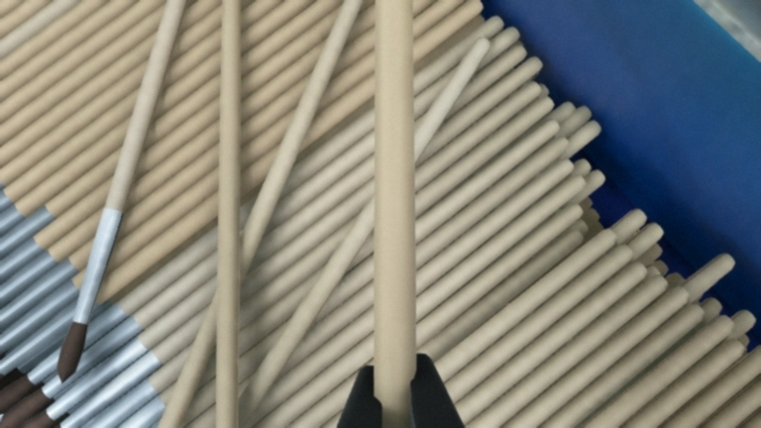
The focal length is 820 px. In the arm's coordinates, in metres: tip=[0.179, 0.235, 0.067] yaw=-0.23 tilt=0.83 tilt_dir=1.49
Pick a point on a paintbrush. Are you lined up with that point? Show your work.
Paintbrush: at (503, 135)
Going straight down, the gripper lands at: (445, 368)
Error right in the image ~ 0.017 m
Error up in the image ~ 0.071 m
Image right, in the arm's axes = (cos(yaw), sin(yaw)) = (cos(-0.23), sin(-0.23)) = (0.974, -0.228)
Image up, in the arm's axes = (-sin(yaw), cos(yaw)) = (0.228, 0.974)
Move = error right * image right + error up * image up = 0.017 * (0.974, -0.228) + 0.071 * (0.228, 0.974) = (0.033, 0.065) m
Target = tip + move = (0.179, 0.235) + (0.033, 0.065) = (0.212, 0.300) m
Distance to move = sqrt(0.033**2 + 0.065**2) = 0.073 m
Lined up (within 0.02 m)? 0.073 >= 0.02, so no
